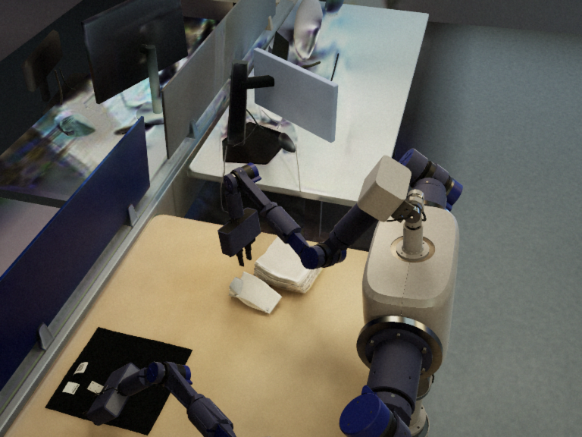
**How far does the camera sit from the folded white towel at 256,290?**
2.20m

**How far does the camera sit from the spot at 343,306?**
2.21m

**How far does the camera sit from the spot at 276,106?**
2.75m

